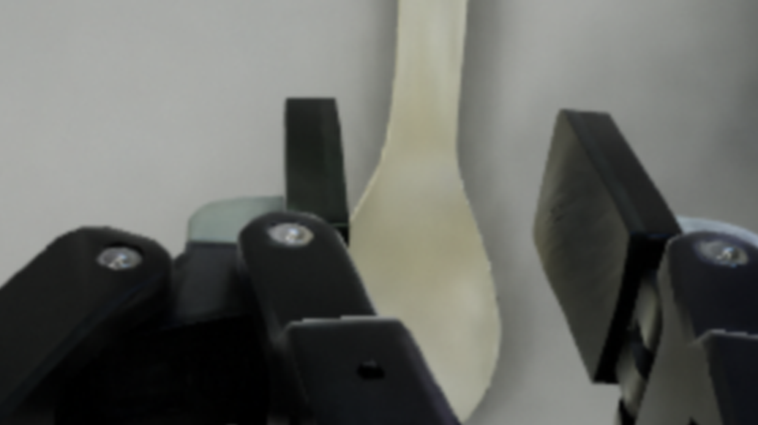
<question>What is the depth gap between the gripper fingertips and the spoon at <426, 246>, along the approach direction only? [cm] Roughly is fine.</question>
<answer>4 centimeters</answer>
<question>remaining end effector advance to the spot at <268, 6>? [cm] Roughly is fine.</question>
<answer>6 centimeters</answer>
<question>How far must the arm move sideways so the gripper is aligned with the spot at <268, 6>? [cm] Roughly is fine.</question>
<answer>2 centimeters left</answer>
